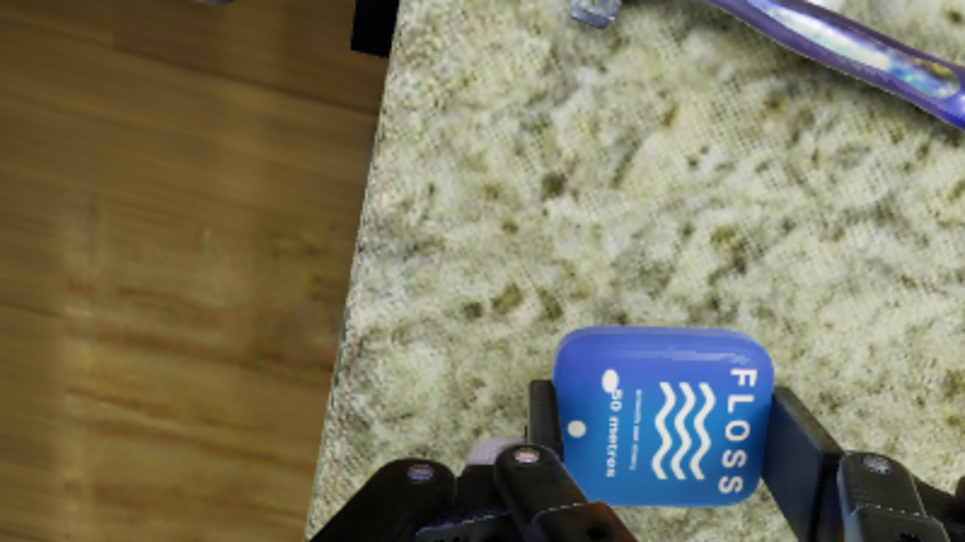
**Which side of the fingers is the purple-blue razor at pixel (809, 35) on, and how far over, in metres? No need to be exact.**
0.04 to the right

